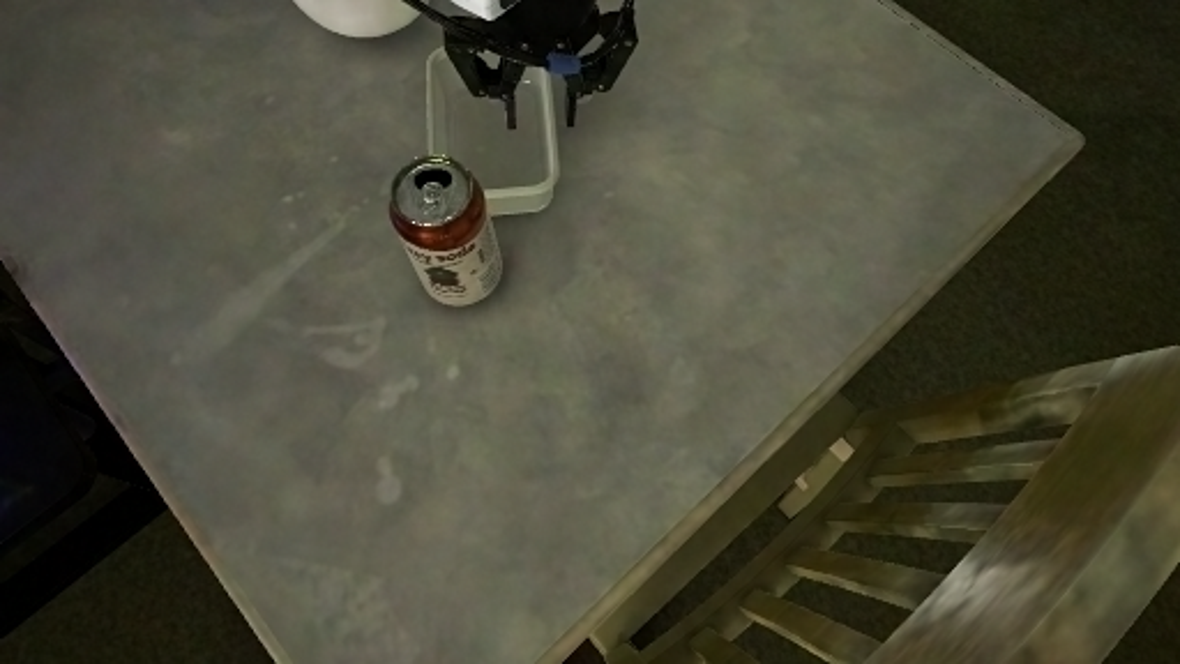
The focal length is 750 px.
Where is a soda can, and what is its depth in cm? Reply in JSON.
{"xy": [445, 236], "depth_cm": 49.1}
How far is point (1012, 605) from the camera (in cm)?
40.2
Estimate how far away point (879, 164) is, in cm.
63.8
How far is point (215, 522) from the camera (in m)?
0.53
